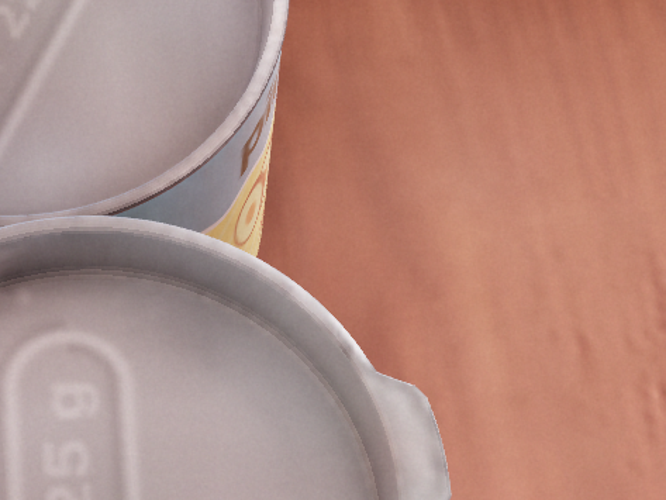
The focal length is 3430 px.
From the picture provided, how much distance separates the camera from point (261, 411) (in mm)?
357

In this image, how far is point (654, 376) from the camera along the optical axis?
0.45m

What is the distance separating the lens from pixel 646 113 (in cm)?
46.4

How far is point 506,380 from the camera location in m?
0.44

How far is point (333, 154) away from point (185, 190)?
0.218ft

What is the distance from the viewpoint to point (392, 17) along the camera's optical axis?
0.47 m

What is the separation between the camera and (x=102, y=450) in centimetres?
35.4

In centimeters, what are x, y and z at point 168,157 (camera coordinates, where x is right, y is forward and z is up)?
(-1.9, 39.9, 1.1)

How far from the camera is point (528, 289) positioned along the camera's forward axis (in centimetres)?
45.0

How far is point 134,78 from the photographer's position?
1.323ft

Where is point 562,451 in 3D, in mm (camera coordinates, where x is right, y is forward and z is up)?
(29, 440, -26)

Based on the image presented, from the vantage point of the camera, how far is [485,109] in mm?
462

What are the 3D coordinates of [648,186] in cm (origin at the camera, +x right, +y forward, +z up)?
(4.2, 45.9, 0.8)
